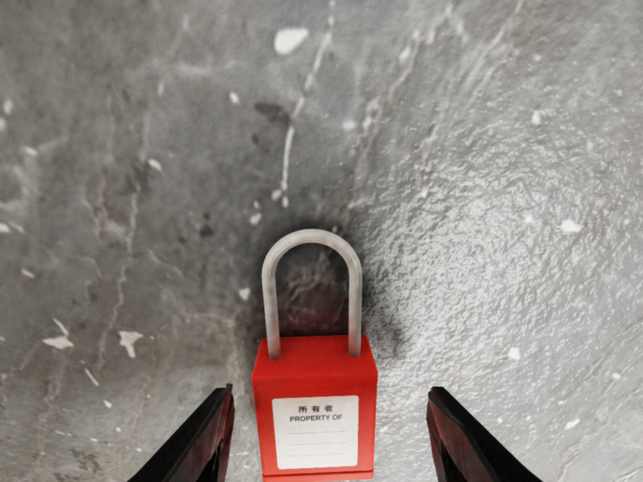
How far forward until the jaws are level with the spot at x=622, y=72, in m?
~0.033 m
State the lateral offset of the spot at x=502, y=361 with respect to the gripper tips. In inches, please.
2.6 in to the right
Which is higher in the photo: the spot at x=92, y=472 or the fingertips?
the fingertips
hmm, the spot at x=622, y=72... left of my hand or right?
right
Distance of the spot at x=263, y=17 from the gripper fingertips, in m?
~0.114 m
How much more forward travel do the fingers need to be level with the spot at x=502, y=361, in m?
~0.019 m
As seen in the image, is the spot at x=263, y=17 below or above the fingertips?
above
